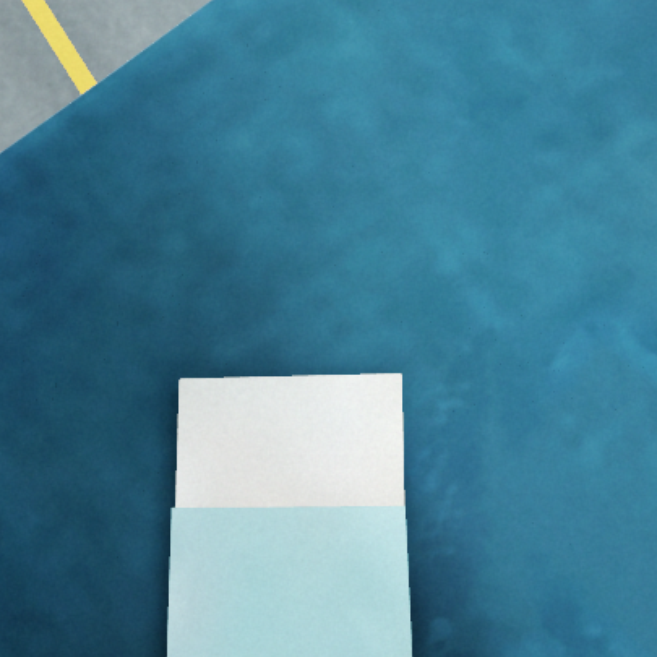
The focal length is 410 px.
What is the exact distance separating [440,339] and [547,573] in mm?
74

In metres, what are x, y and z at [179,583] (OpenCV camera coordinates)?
(-0.042, 0.073, 0.100)

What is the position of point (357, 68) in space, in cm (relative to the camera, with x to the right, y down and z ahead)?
(0.5, -8.0, 15.8)

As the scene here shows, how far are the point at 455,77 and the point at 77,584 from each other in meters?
0.20

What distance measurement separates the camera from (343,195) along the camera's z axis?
0.14 m

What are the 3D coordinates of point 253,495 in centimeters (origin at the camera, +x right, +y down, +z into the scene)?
(-2.3, 4.9, 11.1)

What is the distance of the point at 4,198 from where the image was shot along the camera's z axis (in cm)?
12.5

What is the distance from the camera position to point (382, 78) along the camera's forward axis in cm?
15.9

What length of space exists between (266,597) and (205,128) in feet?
0.48

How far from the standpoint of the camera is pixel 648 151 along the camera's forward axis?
16.7 cm

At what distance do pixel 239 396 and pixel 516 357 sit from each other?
0.09m

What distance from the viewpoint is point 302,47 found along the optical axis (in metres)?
0.16

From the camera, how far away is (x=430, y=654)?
0.365 feet

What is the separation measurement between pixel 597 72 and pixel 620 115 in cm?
1.6

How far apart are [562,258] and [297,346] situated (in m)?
0.09

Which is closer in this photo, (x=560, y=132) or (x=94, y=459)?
(x=94, y=459)

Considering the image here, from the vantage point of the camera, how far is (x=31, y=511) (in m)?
0.10

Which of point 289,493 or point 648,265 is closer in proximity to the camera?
point 289,493

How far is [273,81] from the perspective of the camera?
0.15 metres

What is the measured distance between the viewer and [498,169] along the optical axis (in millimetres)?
157
